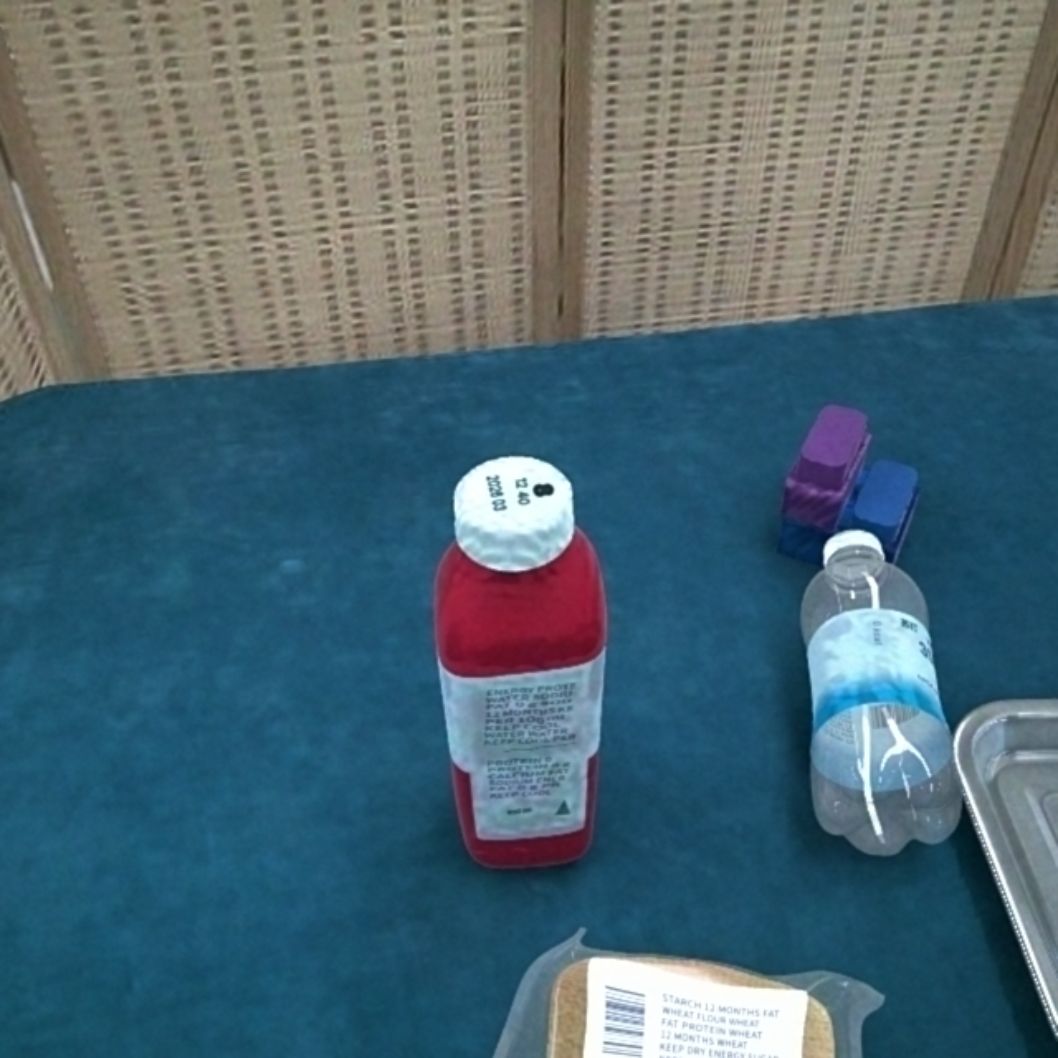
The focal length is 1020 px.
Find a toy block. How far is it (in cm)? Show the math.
Location: (812, 488)
Edges: (802, 522), (854, 410)
Size in pixels = sqrt((854 - 802)^2 + (522 - 410)^2) = 123 px
Physical size ≈ 7.1 cm
Depth = focal length * physical size / size in pixels = 1020 * 7.1 / 123 = 58.9 cm
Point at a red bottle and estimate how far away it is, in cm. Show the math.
Location: (503, 640)
Edges: (444, 709), (601, 689)
Size in pixels = sqrt((601 - 444)^2 + (709 - 689)^2) = 158 px
Physical size ≈ 5.8 cm
Depth = focal length * physical size / size in pixels = 1020 * 5.8 / 158 = 37.4 cm
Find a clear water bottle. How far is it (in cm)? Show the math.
Location: (858, 782)
Edges: (813, 706), (938, 696)
Size in pixels = sqrt((938 - 813)^2 + (706 - 696)^2) = 125 px
Physical size ≈ 5.3 cm
Depth = focal length * physical size / size in pixels = 1020 * 5.3 / 125 = 43.2 cm
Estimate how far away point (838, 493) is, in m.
0.54
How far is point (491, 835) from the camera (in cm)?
41.8
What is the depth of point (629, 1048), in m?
0.34
